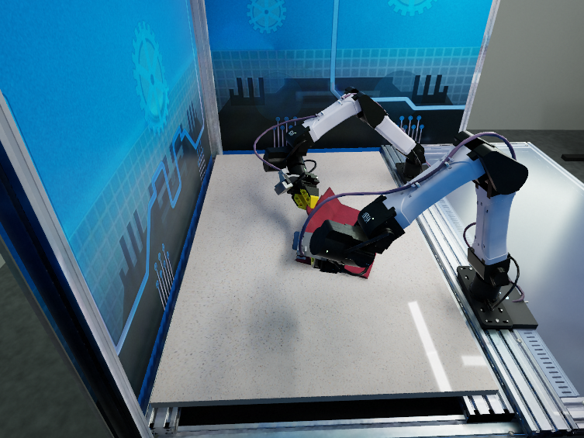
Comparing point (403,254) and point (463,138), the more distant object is point (403,254).
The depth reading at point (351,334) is 90 centimetres.
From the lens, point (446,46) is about 151 centimetres away.
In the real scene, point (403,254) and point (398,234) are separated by 41 centimetres, point to point.
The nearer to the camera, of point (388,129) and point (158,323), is point (158,323).
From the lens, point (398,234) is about 74 centimetres away.
